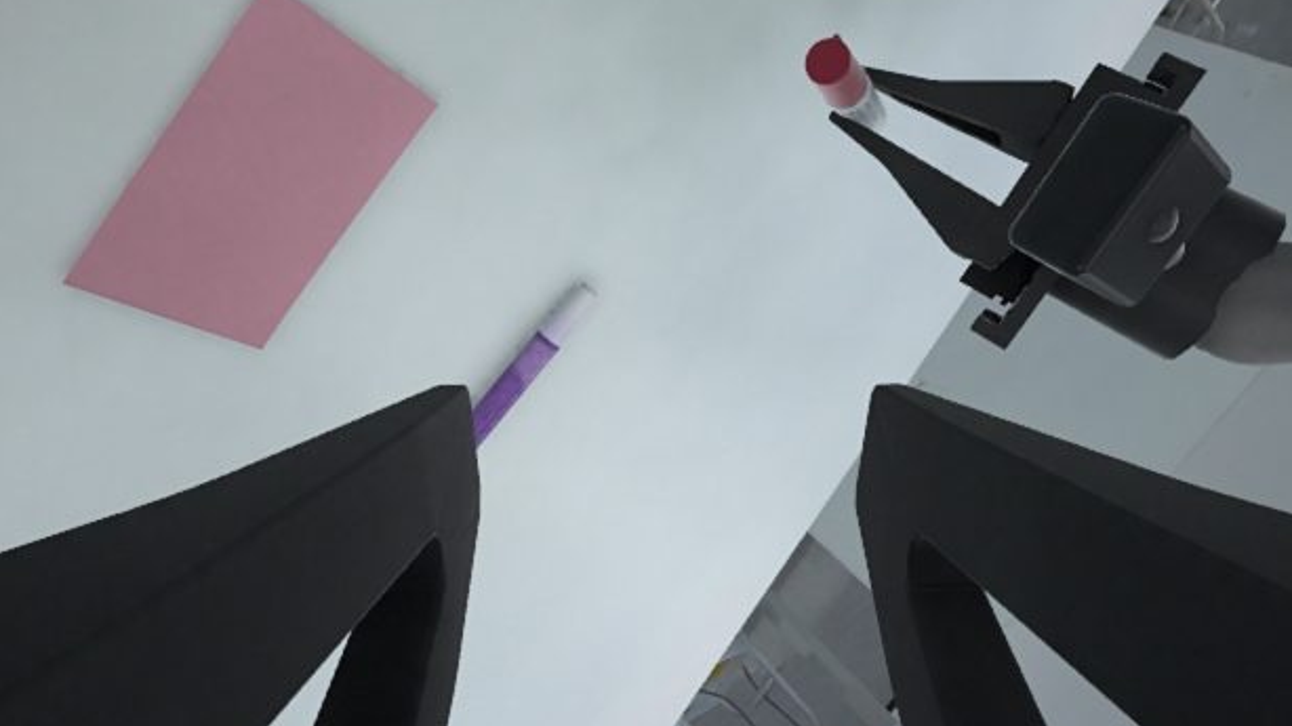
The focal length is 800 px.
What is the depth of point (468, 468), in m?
0.073
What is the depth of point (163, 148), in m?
0.263
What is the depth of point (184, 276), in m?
0.291
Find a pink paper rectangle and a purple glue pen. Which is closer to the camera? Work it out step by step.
Pink paper rectangle: at (217, 266), depth ≈ 29.6 cm
Purple glue pen: at (482, 426), depth ≈ 41.9 cm
Compare the depths: 29.6 < 41.9
Closer to the camera: pink paper rectangle
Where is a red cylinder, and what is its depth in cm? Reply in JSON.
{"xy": [830, 70], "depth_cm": 23.8}
